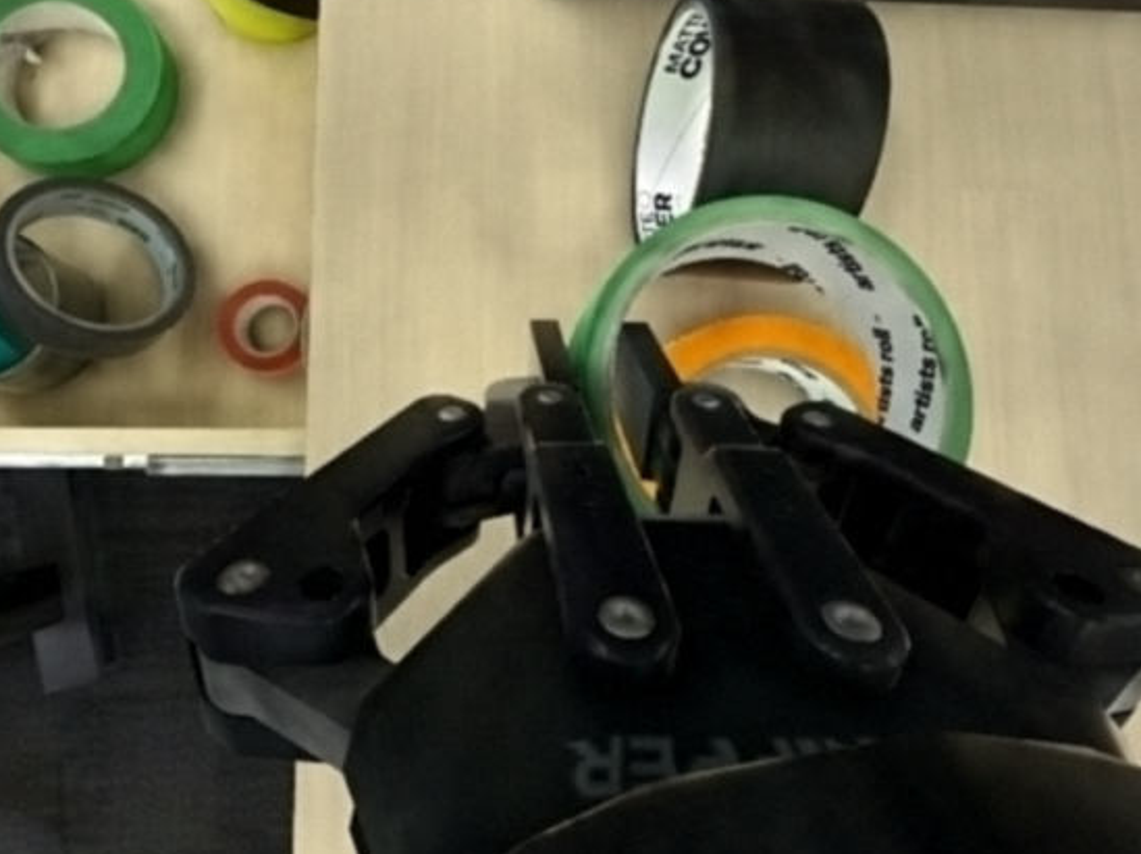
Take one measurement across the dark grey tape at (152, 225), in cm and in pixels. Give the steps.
Real size ≈ 9.8 cm
Edges: (48, 348), (127, 189)
Size in the image = √((127 − 48)² + (348 − 189)²) = 178 px
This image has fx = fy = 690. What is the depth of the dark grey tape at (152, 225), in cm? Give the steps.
Depth = focal length × real size / size in the image = 690 × 9.8 / 178 = 38.0 cm
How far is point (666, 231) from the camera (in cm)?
15.8
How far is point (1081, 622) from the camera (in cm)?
8.4
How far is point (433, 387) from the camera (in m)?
0.257
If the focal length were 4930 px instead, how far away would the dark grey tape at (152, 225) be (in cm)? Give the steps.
Depth = focal length × real size / size in the image = 4930 × 9.8 / 178 = 271.4 cm
